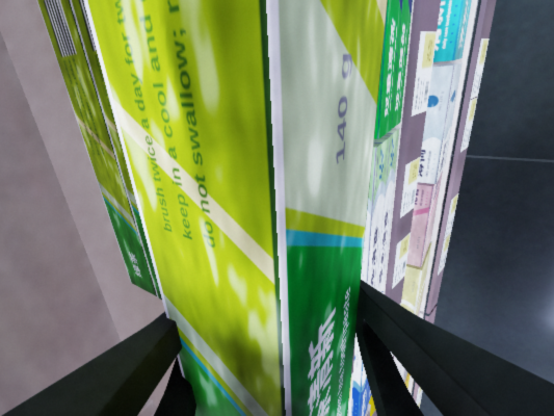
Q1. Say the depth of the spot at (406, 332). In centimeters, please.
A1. 7.1cm

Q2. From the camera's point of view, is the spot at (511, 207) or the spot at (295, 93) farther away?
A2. the spot at (511, 207)

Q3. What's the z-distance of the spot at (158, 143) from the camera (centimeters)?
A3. 5.4cm

